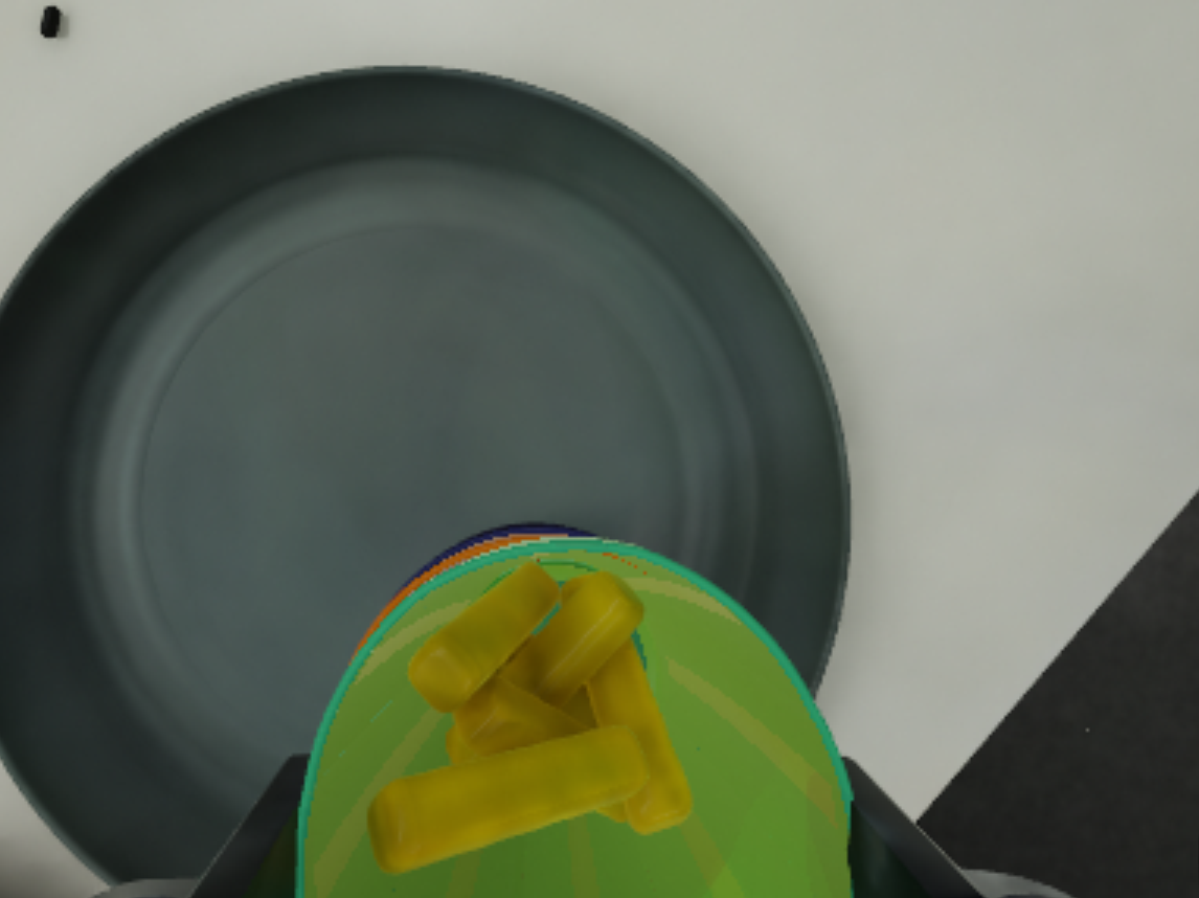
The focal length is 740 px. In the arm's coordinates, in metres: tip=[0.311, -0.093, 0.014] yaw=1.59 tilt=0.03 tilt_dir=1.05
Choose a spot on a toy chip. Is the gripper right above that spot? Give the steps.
Toy chip: at (582, 777)
Spot straight below the gripper: (566, 790)
Offset right in the image ~ 0.003 m
Offset up in the image ~ 0.001 m
Image right, in the arm's axes = (cos(yaw), sin(yaw)) = (cos(1.59), sin(1.59)) = (-0.019, 1.000)
Image up, in the arm's axes = (-sin(yaw), cos(yaw)) = (-1.000, -0.019)
Move = offset right * image right + offset up * image up = 0.003 * (-0.019, 1.000) + 0.001 * (-1.000, -0.019) = (-0.001, 0.003) m
Goal = tip + move = (0.311, -0.093) + (-0.001, 0.003) = (0.310, -0.090) m
Length of the move = sqrt((-0.001)**2 + 0.003**2) = 0.003 m
Lined up (within 0.02 m)? 0.003 < 0.02, so yes
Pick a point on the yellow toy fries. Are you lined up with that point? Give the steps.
Yellow toy fries: at (626, 679)
Spot straight below the gripper: (566, 790)
Offset right in the image ~ 0.014 m
Offset up in the image ~ 0.010 m
Image right, in the arm's axes = (cos(yaw), sin(yaw)) = (cos(1.59), sin(1.59)) = (-0.019, 1.000)
Image up, in the arm's axes = (-sin(yaw), cos(yaw)) = (-1.000, -0.019)
Move = offset right * image right + offset up * image up = 0.014 * (-0.019, 1.000) + 0.010 * (-1.000, -0.019) = (-0.010, 0.014) m
Goal = tip + move = (0.311, -0.093) + (-0.010, 0.014) = (0.301, -0.079) m
Length of the move = sqrt((-0.010)**2 + 0.014**2) = 0.017 m
Lined up (within 0.02 m)? 0.017 < 0.02, so yes
